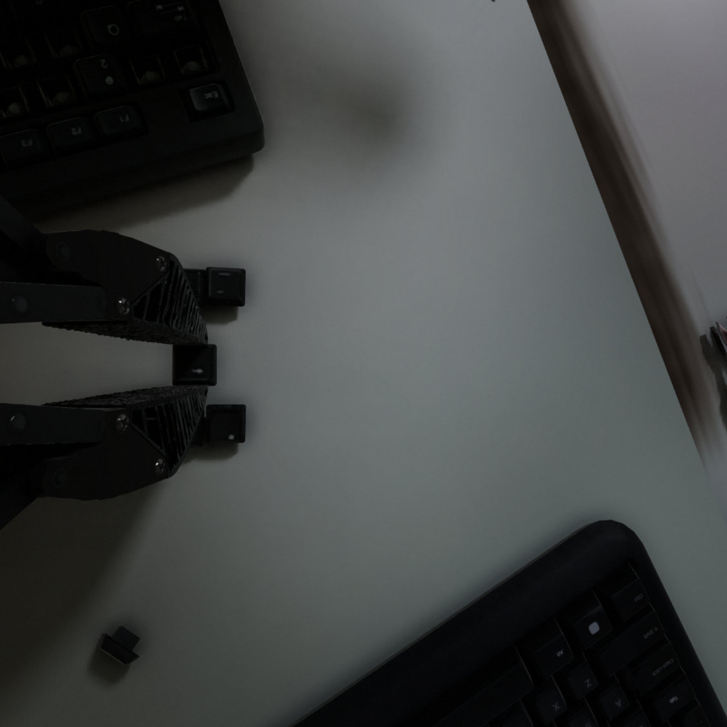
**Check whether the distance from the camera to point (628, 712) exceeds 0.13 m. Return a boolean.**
True

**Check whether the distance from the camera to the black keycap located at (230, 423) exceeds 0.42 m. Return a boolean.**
False

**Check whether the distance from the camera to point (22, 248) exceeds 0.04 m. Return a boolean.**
True

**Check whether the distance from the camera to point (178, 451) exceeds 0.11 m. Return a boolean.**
True

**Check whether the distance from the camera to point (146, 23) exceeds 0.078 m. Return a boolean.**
True

